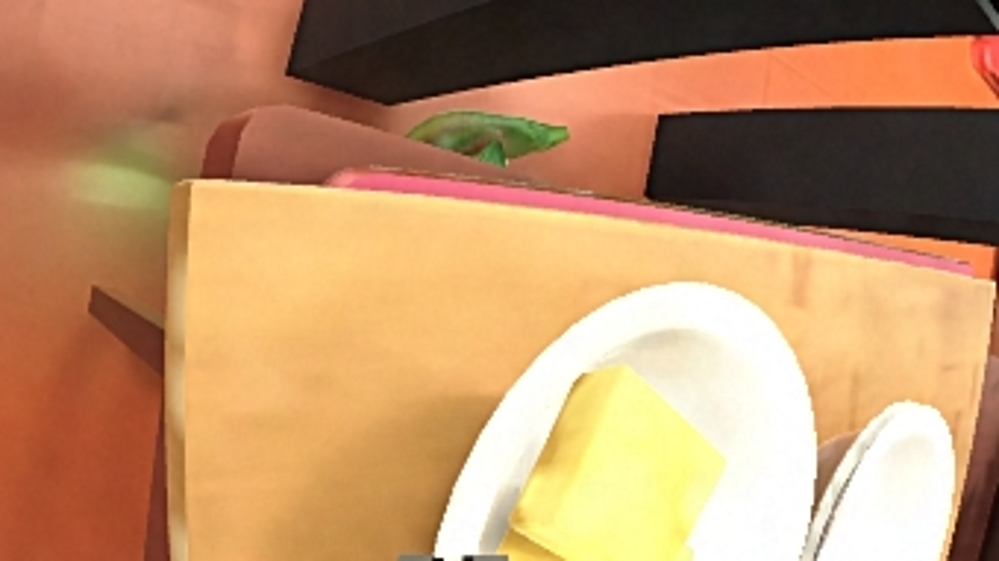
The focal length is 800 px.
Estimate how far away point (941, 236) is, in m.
0.928
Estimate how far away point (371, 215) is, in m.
0.144
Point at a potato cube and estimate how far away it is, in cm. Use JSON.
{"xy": [612, 430], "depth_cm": 12.7}
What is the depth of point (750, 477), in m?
0.165
